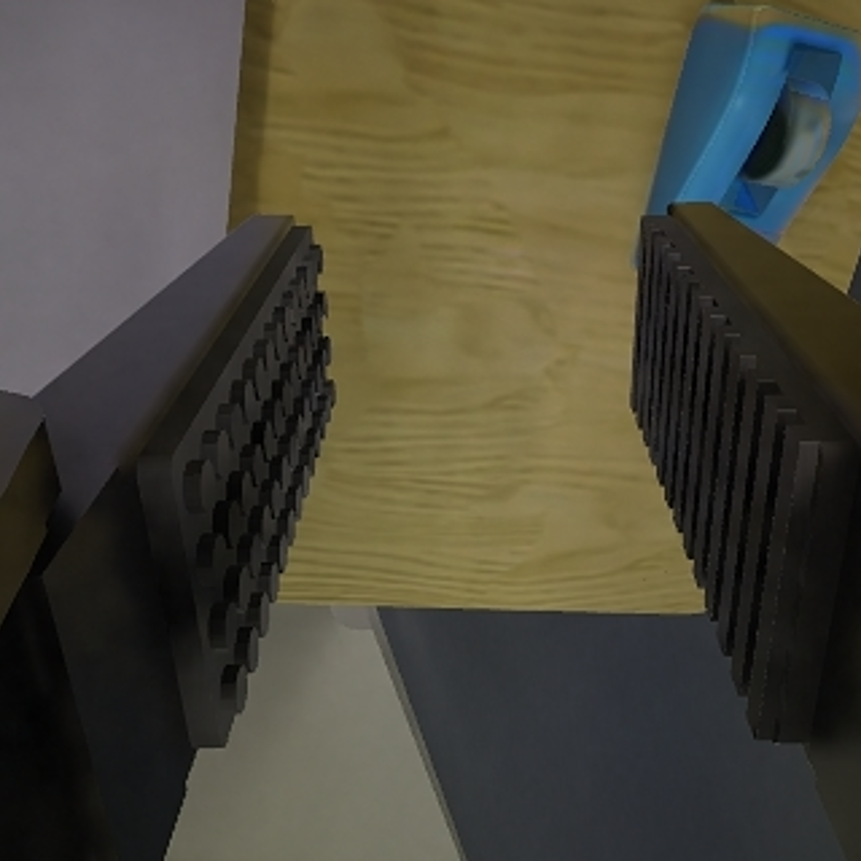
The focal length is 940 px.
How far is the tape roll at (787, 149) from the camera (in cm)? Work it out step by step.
True span ≈ 2.1 cm
Edge pixels: (767, 125), (820, 153)
Apparent span = sqrt((820 - 767)^2 + (153 - 125)^2) = 60 px
Depth = focal length * true span / apparent span = 940 * 2.1 / 60 = 32.9 cm
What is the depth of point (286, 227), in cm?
9.7
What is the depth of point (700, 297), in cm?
7.4
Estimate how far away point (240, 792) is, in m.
1.39
